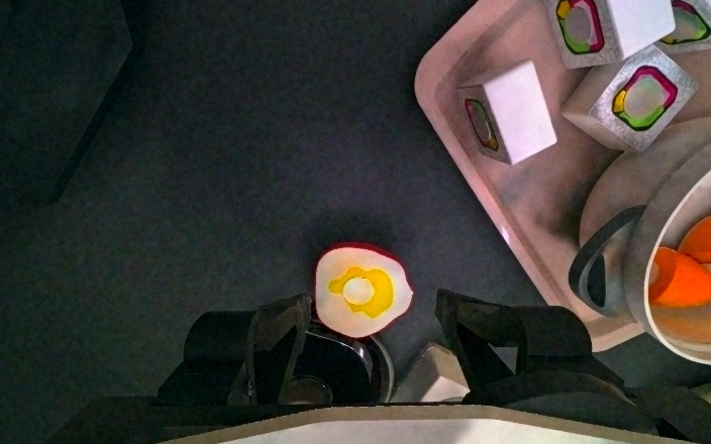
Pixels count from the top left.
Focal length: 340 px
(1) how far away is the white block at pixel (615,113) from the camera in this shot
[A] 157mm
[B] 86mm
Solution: A
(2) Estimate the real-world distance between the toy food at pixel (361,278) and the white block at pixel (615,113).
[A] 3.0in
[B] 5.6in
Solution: B
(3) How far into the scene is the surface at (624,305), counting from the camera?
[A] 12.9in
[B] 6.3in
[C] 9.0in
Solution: B
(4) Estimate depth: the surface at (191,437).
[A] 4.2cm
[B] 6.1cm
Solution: B
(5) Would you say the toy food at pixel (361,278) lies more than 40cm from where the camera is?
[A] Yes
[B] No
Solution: B
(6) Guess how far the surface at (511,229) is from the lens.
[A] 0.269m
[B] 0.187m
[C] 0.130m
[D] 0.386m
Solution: B
